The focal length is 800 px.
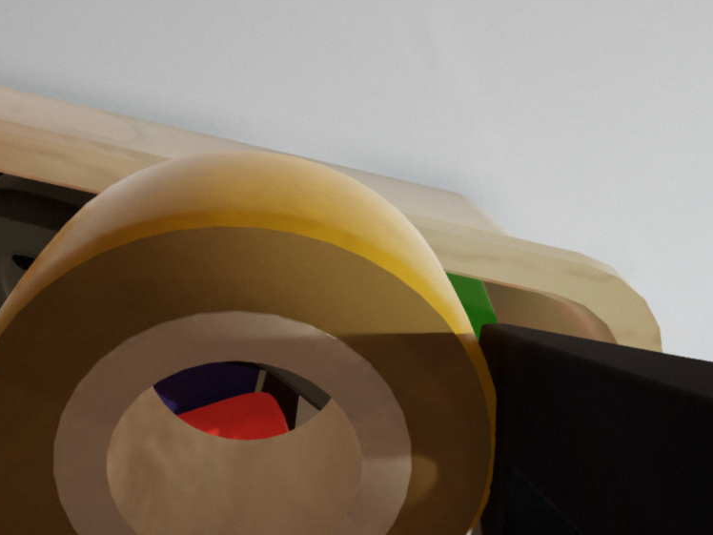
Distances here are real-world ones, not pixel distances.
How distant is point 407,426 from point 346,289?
0.013 metres

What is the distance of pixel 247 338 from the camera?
0.192ft

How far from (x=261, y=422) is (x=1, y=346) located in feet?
0.485

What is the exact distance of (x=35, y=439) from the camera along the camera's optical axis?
0.199 ft

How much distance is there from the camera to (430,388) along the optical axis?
0.062 metres

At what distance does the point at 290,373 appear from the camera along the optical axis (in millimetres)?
174

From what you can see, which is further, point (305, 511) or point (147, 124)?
point (147, 124)

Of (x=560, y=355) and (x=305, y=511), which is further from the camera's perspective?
(x=305, y=511)

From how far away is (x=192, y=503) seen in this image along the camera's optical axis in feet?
0.239

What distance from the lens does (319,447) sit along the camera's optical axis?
0.078 meters

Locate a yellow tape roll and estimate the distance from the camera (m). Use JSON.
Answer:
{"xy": [336, 310], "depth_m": 0.059}

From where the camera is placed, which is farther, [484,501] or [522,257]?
[522,257]

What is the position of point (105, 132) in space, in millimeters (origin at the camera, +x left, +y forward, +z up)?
(56, 177, 30)

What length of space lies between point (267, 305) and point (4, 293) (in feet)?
0.403

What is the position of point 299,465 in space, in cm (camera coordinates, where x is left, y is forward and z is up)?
(0.6, 7.8, -1.9)

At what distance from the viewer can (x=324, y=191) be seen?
0.064m

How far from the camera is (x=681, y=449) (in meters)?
0.031

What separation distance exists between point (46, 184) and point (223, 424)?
0.075 m
